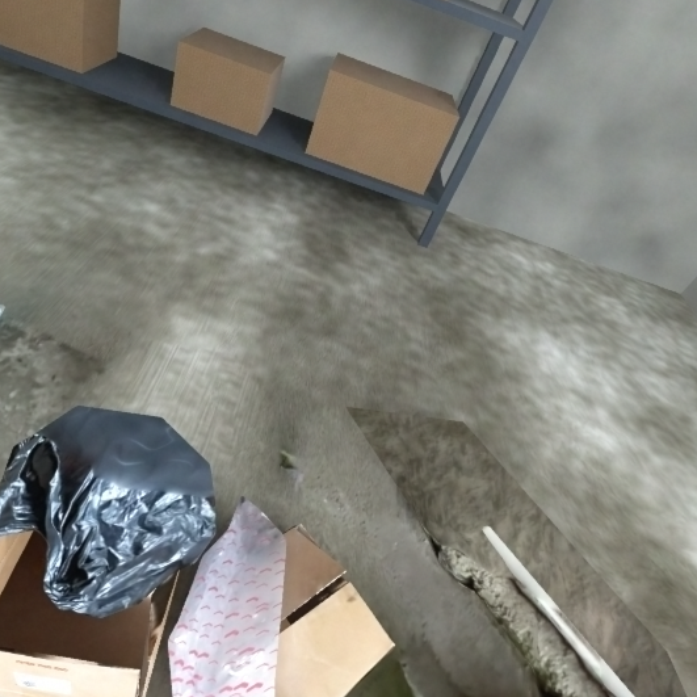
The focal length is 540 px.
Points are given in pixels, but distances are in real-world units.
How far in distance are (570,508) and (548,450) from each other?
0.19 metres

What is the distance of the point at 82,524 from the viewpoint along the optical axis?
2.192 ft

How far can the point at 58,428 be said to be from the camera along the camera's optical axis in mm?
785

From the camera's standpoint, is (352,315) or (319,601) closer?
(319,601)

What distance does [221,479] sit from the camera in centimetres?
108.0

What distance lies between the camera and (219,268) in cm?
169.3

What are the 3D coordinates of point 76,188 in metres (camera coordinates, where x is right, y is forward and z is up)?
(-0.915, 1.763, 0.524)

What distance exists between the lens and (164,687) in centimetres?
74.9

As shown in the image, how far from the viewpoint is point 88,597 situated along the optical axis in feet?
2.10

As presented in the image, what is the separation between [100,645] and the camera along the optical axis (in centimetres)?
75.5

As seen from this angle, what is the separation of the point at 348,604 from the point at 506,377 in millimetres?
1078

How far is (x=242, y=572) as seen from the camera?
2.653ft

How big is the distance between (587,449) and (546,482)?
0.26 m

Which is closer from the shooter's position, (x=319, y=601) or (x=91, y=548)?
(x=91, y=548)

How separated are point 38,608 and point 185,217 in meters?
1.40

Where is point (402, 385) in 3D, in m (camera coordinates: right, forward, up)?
(0.141, 1.559, -0.115)
